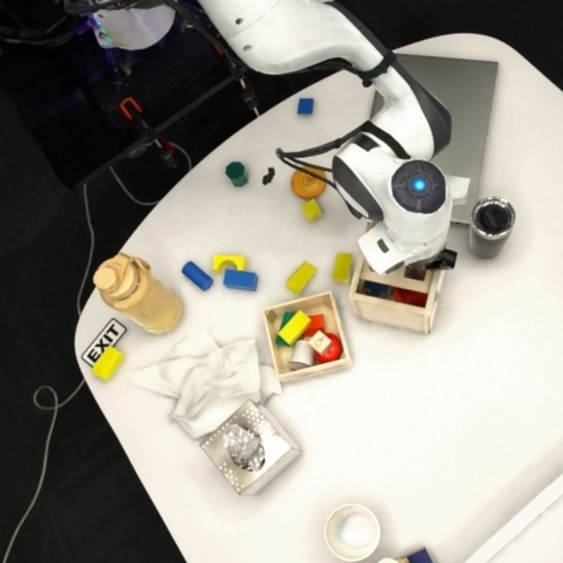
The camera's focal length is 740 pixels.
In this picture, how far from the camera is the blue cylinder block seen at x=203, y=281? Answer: The camera is 4.6 ft from the blue cylinder block seen at x=203, y=281.
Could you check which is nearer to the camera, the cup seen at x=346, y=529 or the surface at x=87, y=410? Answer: The cup seen at x=346, y=529 is closest.
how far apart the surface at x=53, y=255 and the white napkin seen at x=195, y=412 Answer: My estimate is 4.0 ft.
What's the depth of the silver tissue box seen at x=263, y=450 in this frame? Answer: It's about 3.9 ft away.
